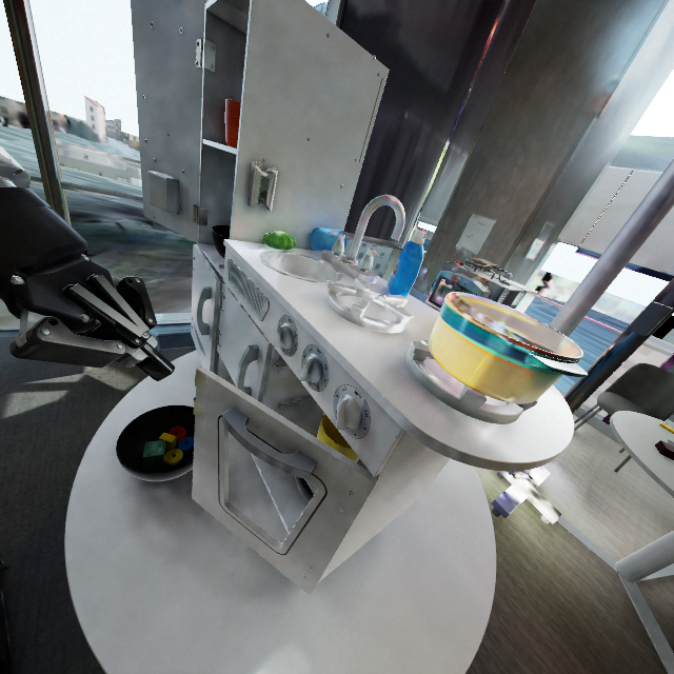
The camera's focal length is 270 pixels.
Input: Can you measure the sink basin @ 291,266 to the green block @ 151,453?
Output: 48.4 centimetres
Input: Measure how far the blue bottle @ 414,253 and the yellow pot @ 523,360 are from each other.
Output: 31.6 centimetres
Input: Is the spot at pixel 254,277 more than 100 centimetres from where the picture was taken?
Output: no
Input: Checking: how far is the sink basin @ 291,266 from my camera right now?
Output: 58.3 centimetres
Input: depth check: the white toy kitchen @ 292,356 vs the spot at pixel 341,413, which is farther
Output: the white toy kitchen @ 292,356
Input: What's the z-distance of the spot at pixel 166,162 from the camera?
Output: 70.4 centimetres
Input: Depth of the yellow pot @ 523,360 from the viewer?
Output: 21.1 centimetres
